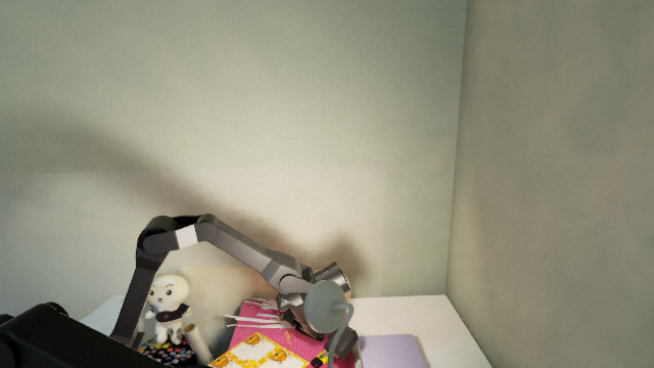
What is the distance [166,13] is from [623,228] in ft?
3.334

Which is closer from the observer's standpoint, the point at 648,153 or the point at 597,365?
the point at 648,153

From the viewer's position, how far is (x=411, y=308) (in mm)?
1044

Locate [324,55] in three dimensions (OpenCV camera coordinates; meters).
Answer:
(-0.007, -0.333, 0.941)

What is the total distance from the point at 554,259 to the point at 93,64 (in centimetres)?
111.4

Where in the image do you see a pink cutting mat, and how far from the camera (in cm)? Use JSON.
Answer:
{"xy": [307, 347], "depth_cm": 89.2}

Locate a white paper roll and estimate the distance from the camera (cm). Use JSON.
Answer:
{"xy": [191, 330], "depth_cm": 97.6}

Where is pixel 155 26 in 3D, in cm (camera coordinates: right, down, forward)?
(-42.8, -39.5, 90.7)

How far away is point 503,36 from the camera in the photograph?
0.754 meters

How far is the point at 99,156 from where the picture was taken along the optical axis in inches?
38.79

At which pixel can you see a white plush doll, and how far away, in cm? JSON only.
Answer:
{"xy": [172, 313], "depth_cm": 103.2}

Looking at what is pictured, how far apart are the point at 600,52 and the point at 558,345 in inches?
18.26

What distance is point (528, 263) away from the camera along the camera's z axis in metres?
0.686

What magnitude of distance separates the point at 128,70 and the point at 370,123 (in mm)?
644

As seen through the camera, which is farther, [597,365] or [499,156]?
[499,156]

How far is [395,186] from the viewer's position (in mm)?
1042

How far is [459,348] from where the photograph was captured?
34.77 inches

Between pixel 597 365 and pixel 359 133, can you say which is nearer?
pixel 597 365

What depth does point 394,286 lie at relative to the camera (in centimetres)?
112.7

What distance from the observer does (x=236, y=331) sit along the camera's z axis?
95.2 centimetres
